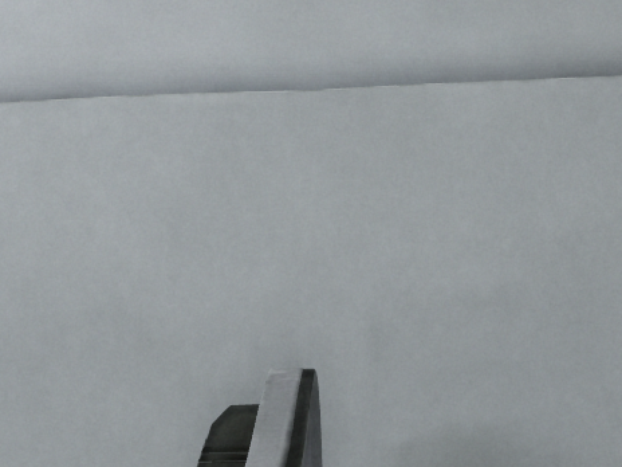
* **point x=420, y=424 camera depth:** 7.6in.
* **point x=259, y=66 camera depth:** 7.6in.
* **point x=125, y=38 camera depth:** 7.7in.
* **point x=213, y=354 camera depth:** 7.7in.
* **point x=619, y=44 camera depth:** 7.4in.
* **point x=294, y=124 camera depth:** 7.4in.
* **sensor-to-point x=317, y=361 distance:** 7.6in.
